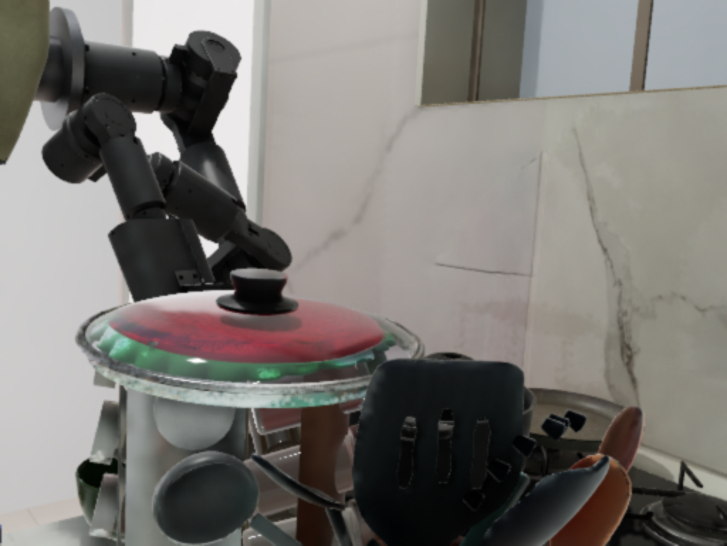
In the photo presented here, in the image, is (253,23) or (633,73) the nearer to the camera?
(633,73)

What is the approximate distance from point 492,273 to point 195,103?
0.61 metres

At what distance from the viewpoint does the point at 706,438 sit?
1023 millimetres

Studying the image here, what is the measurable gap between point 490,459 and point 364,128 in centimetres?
134.4

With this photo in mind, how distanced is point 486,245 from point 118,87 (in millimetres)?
698

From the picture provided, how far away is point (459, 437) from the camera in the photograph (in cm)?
33.6

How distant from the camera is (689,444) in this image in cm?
104.3

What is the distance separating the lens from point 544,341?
48.91 inches

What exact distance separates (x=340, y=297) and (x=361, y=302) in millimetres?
83

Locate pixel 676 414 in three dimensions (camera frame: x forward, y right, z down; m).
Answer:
(1.057, 0.464, 0.209)

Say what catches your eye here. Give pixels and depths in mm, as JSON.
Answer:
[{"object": "large glass lid", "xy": [269, 367], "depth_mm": 409}, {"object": "grey ladle", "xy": [212, 515], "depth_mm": 425}, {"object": "dark spoon", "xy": [545, 508], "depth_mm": 321}]

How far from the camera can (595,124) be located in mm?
1148

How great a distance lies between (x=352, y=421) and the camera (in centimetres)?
76.9

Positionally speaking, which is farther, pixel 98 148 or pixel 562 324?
pixel 562 324

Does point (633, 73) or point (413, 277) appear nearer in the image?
point (633, 73)

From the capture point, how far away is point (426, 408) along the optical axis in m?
0.33

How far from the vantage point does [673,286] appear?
3.457ft

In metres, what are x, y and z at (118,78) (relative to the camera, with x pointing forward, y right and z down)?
(0.999, -0.343, -0.271)
